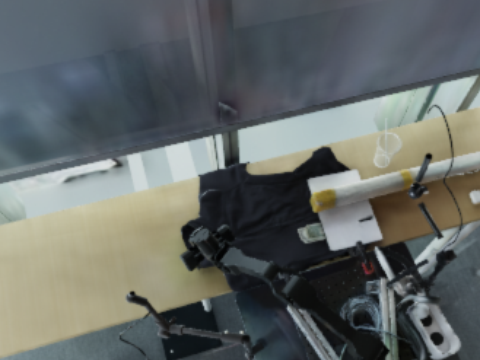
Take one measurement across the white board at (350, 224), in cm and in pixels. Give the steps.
Physical size ≈ 20.2 cm
Opposite edges: (324, 232), (376, 218)
Size in the image = √((376 − 324)² + (232 − 218)²) = 54 px
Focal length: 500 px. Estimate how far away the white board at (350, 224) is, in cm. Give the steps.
Depth = focal length × physical size / size in the image = 500 × 20.2 / 54 = 187.0 cm
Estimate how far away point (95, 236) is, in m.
1.75
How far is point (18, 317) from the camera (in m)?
1.64
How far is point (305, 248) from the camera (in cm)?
175.1
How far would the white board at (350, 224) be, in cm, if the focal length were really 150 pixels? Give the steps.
Depth = focal length × physical size / size in the image = 150 × 20.2 / 54 = 56.1 cm
